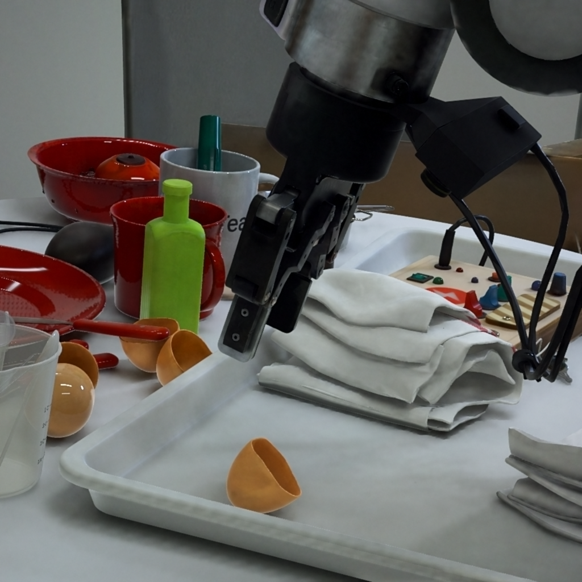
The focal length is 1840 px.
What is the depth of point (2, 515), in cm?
107.5
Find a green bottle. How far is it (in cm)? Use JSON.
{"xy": [178, 254], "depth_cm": 136.3}
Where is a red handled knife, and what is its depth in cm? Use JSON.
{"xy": [133, 332], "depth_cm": 129.5}
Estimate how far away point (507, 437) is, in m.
1.248
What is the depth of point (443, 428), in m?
1.234
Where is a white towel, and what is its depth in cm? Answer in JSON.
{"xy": [419, 353], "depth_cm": 123.9}
